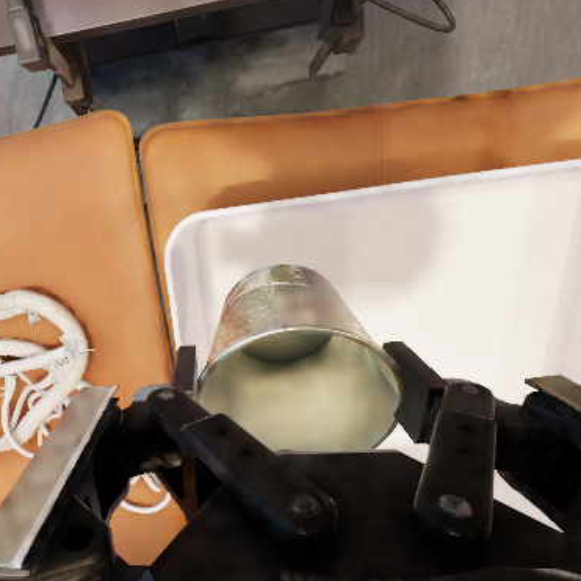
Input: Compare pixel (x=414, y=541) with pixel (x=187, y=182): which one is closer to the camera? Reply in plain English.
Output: In the comparison between pixel (x=414, y=541) and pixel (x=187, y=182), the closer to the camera is pixel (x=414, y=541).
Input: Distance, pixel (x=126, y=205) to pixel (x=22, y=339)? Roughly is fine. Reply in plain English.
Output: As the crow flies, pixel (x=126, y=205) to pixel (x=22, y=339) is 19 centimetres.
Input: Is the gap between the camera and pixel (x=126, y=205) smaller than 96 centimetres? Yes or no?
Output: Yes.
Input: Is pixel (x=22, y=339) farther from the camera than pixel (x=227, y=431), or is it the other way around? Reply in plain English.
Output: Between pixel (x=22, y=339) and pixel (x=227, y=431), the object deeper in the scene is pixel (x=22, y=339).
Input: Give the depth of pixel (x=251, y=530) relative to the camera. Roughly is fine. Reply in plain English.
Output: Measured from the camera, pixel (x=251, y=530) is 7 centimetres away.
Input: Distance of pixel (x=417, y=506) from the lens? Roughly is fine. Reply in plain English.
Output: From the viewpoint of this photo, pixel (x=417, y=506) is 8 centimetres away.
